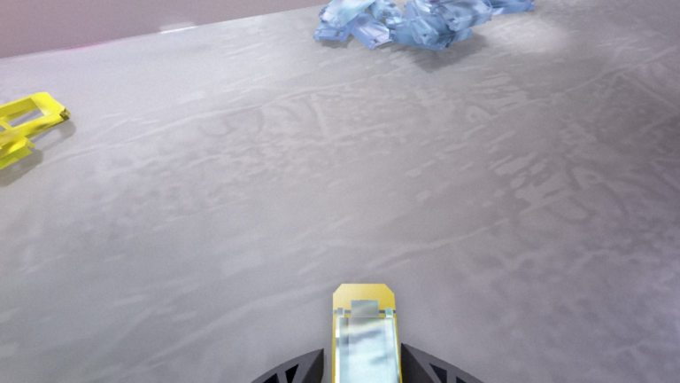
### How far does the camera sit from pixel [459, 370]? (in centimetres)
9.6 centimetres

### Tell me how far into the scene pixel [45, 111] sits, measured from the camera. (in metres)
0.175 metres

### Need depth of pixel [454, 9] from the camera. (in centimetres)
20.2 centimetres

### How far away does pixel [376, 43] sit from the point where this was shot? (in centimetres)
23.4 centimetres

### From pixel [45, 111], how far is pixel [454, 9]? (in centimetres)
28.0 centimetres

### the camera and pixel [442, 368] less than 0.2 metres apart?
yes

